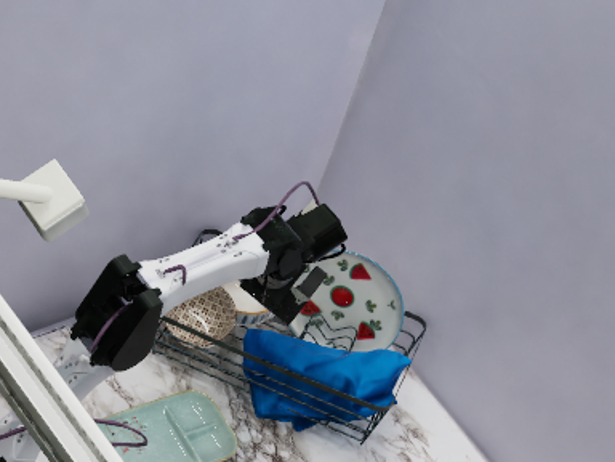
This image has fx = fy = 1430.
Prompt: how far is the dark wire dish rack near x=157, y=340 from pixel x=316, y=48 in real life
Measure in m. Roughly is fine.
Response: 0.5

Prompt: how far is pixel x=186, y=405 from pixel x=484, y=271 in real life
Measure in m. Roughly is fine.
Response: 0.5

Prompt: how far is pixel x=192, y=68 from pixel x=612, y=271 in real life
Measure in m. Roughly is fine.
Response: 0.7

